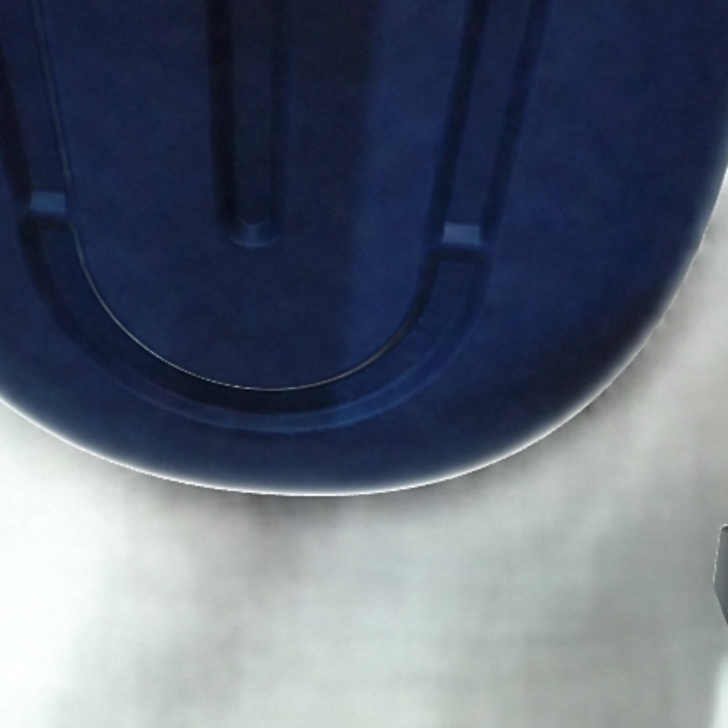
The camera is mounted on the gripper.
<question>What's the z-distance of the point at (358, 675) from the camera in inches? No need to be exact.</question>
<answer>Approximately 6 inches.</answer>
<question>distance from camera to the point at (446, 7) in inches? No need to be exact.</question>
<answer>Approximately 4 inches.</answer>
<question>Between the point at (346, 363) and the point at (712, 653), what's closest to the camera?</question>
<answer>The point at (346, 363).</answer>
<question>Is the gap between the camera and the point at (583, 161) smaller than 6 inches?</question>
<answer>Yes.</answer>
